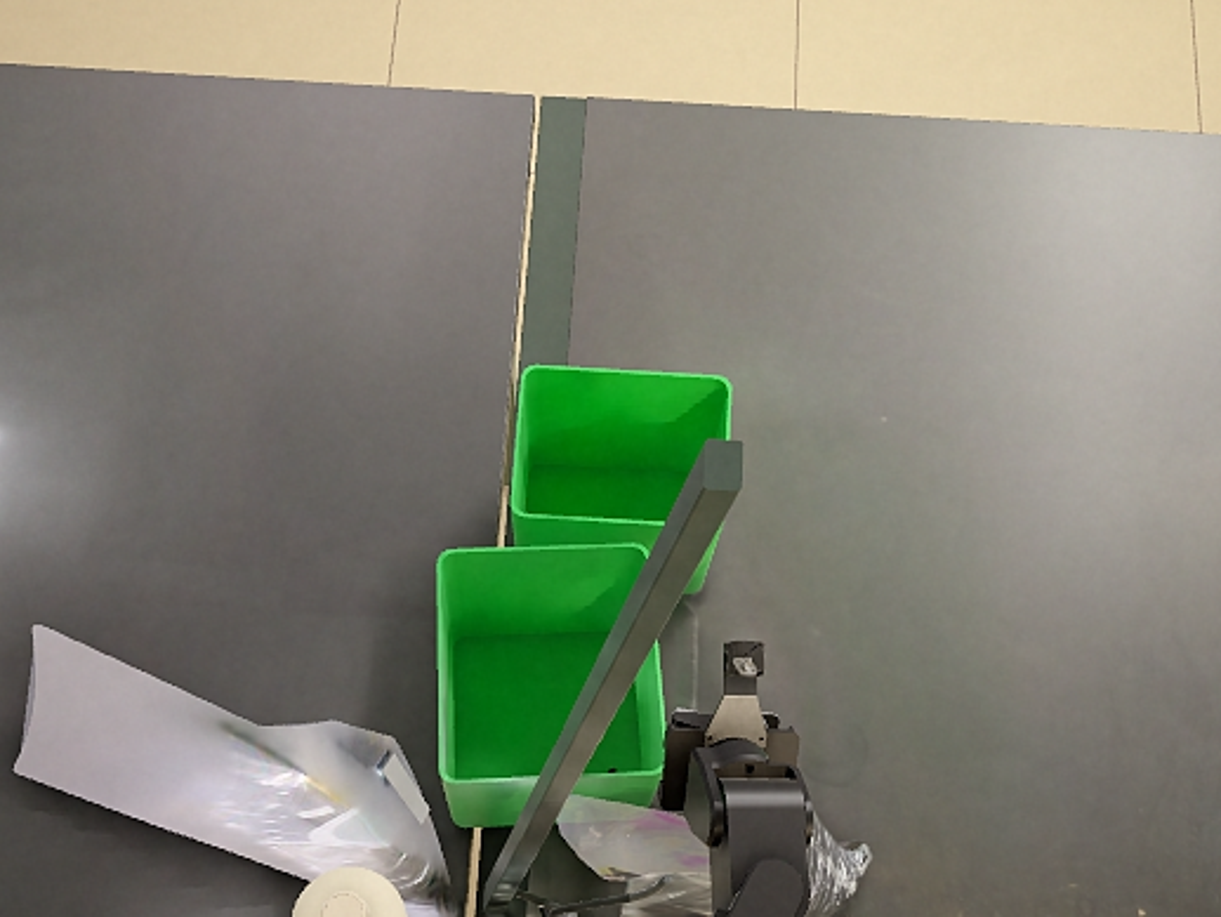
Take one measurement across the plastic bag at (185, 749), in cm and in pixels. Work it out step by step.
Physical span: about 39.3 cm
Edge pixels: (28, 694), (438, 840)
Span in the image = sqrt((438 - 28)^2 + (840 - 694)^2) = 435 px
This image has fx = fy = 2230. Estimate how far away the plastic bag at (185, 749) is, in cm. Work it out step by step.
Distance from the camera = focal length * physical span / span in the image = 2230 * 39.3 / 435 = 201.5 cm
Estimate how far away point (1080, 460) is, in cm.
220.7
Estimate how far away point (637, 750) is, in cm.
205.9
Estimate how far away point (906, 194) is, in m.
2.334
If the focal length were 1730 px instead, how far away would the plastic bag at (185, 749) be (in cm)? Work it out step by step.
Distance from the camera = focal length * physical span / span in the image = 1730 * 39.3 / 435 = 156.3 cm
